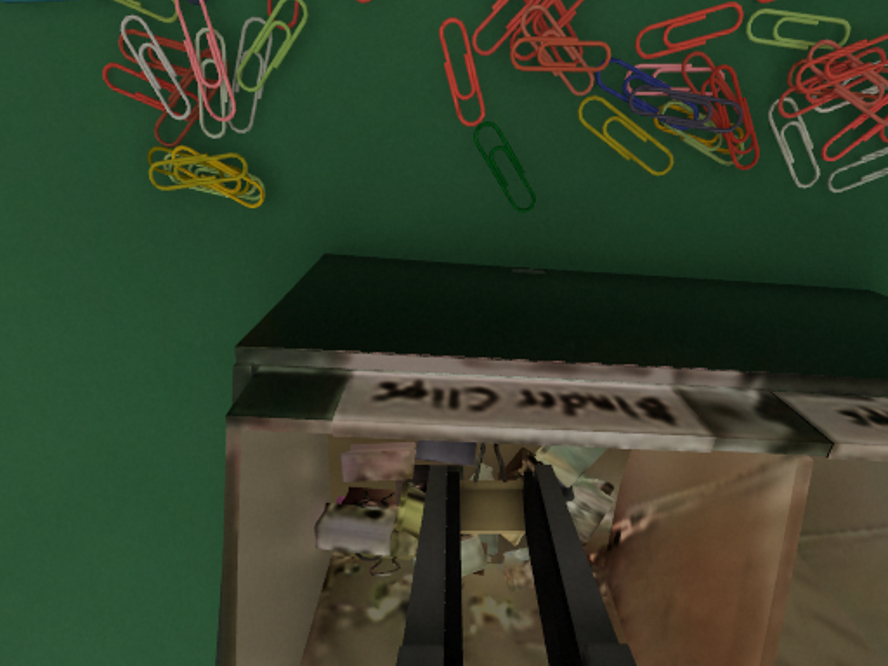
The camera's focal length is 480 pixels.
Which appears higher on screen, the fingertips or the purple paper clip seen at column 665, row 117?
The purple paper clip seen at column 665, row 117.
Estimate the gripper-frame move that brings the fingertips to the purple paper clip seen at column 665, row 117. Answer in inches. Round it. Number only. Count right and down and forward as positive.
2, -3, 2
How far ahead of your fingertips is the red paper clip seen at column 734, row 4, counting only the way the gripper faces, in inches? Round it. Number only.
2
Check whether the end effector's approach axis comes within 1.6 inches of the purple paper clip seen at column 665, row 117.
No.
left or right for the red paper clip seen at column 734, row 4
right
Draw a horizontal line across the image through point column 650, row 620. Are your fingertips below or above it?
Above.
